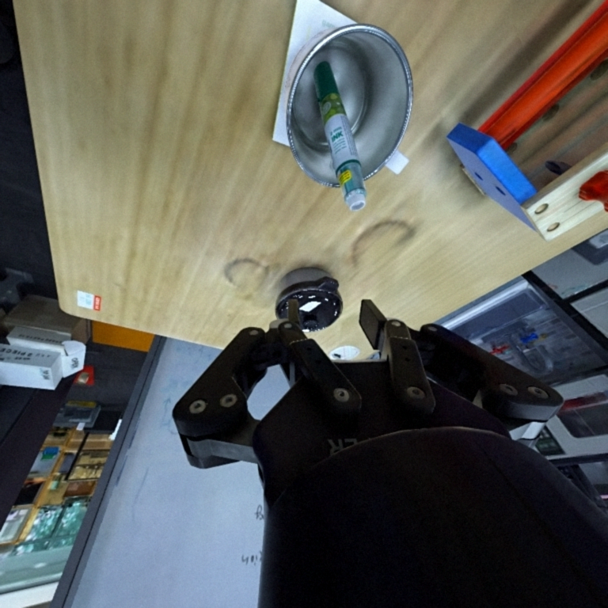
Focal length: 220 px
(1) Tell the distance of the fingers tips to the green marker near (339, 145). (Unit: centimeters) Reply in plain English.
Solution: It's 13.0 centimeters.
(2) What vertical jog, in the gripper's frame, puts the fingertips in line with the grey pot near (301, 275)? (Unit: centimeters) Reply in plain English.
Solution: It's 4.0 centimeters down.
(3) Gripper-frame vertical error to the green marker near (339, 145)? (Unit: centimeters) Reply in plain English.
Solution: Go 11.7 centimeters up.
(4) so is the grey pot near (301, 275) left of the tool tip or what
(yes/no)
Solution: yes
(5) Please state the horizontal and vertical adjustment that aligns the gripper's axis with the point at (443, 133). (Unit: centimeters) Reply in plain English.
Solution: Roughly 15.5 centimeters right and 14.9 centimeters up.
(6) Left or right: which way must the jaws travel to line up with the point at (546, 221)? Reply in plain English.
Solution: My answer: right.
